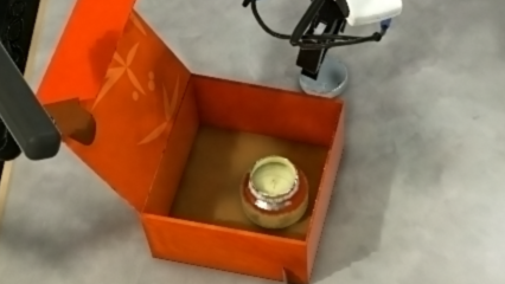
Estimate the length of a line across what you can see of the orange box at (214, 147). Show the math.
Actual size ≈ 37.7 cm
Edge pixels: (71, 13), (318, 245)
Size in pixels = √((318 - 71)² + (245 - 13)²) = 339 px
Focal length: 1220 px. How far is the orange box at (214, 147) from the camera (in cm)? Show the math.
Depth = focal length × actual size / size in pixels = 1220 × 37.7 / 339 = 135.7 cm
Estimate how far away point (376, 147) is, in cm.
156.5
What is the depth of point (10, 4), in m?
1.700
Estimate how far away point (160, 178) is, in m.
1.441
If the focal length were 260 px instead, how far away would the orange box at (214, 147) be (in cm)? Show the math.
Depth = focal length × actual size / size in pixels = 260 × 37.7 / 339 = 28.9 cm
